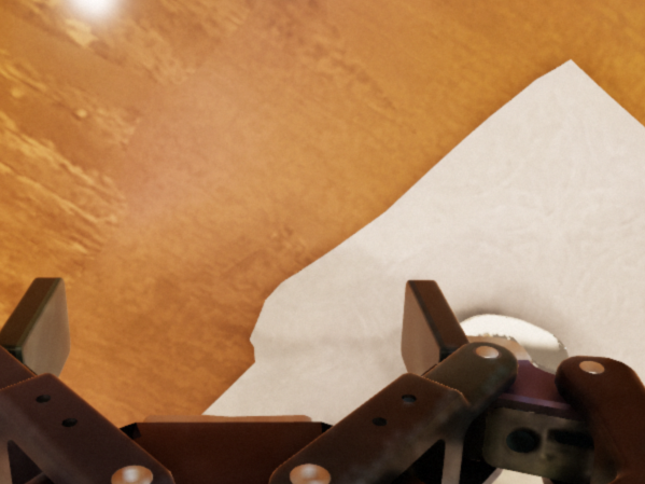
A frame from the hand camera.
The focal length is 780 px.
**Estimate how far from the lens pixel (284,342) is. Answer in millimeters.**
320

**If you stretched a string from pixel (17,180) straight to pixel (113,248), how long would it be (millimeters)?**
44

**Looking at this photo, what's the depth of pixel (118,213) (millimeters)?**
296

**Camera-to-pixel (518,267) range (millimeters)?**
317

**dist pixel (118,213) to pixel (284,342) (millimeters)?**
85

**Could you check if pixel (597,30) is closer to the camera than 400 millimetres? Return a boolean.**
true

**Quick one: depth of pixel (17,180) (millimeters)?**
287

